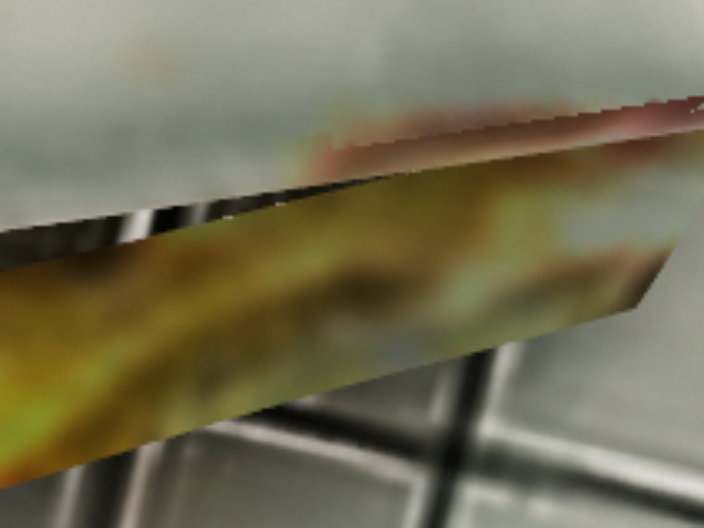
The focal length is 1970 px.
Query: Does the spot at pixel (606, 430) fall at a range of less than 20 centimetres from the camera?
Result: no
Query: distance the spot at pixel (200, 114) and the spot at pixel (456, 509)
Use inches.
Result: around 2.7 inches
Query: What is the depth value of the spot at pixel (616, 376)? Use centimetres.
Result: around 23.5 centimetres
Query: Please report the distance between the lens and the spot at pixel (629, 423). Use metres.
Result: around 0.236 metres
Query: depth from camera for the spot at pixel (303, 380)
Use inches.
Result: around 8.5 inches
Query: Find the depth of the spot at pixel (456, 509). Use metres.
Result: around 0.233 metres
